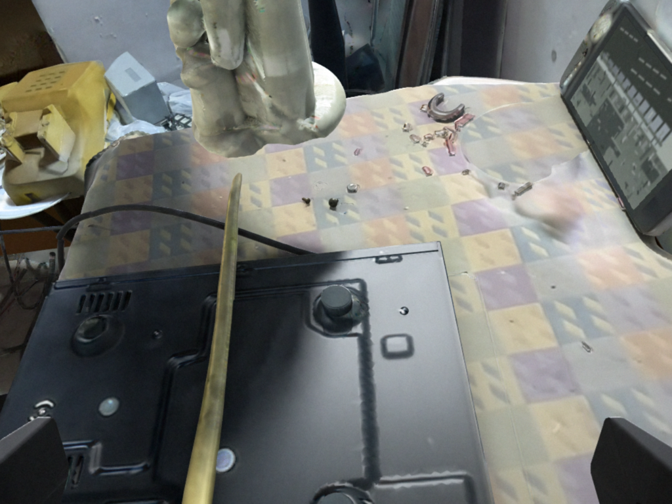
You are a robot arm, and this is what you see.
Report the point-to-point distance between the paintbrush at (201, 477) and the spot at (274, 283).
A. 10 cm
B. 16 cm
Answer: A
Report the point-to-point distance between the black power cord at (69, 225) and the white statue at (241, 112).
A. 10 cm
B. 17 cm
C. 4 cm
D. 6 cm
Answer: B
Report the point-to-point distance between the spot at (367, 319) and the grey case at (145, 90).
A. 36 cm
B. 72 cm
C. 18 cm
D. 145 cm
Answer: B
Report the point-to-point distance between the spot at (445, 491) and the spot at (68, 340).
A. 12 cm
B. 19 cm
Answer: B
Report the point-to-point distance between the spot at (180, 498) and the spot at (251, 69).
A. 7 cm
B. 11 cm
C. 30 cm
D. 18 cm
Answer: D
